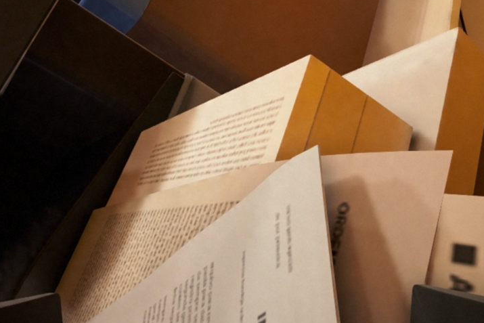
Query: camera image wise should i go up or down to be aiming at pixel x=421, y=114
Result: Up
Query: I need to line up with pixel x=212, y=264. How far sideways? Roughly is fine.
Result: Left: 1 centimeter
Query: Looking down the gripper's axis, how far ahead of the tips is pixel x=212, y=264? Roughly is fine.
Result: About 6 centimeters
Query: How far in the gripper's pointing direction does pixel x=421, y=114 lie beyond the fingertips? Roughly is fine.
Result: About 15 centimeters
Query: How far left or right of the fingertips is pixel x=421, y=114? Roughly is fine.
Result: Right: 10 centimeters
